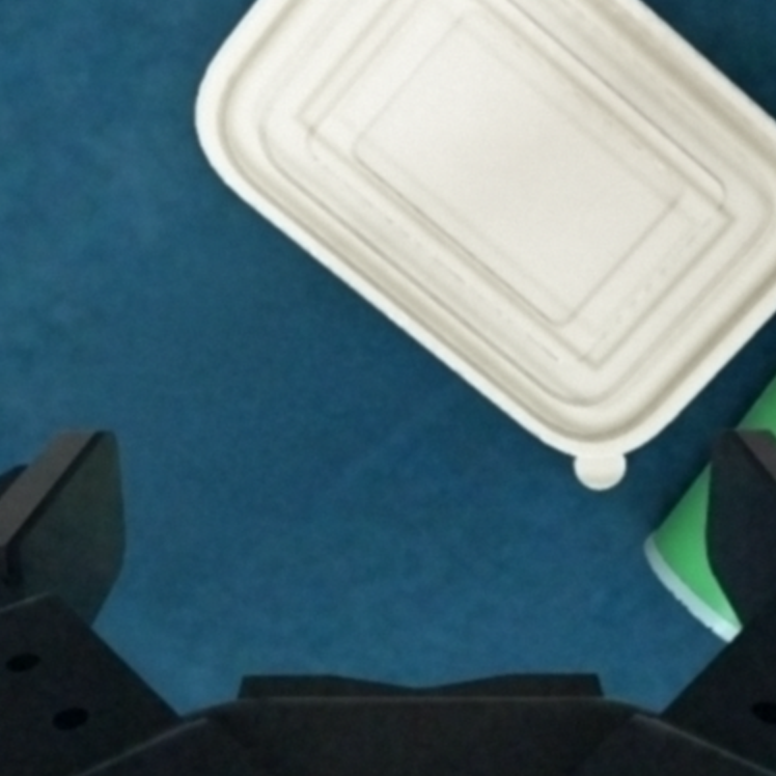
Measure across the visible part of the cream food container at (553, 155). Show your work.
Physical size: about 12.3 cm
Edges: (375, 306), (644, 5)
Apparent size = sqrt((644 - 375)^2 + (306 - 5)^2) = 404 px
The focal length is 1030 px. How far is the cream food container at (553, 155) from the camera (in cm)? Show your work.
Distance from the camera = focal length * physical size / apparent size = 1030 * 12.3 / 404 = 31.4 cm
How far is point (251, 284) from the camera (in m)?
0.377
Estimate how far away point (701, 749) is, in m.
0.067
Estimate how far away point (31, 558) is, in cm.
11.4
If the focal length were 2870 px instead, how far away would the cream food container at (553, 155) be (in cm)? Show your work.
Distance from the camera = focal length * physical size / apparent size = 2870 * 12.3 / 404 = 87.4 cm
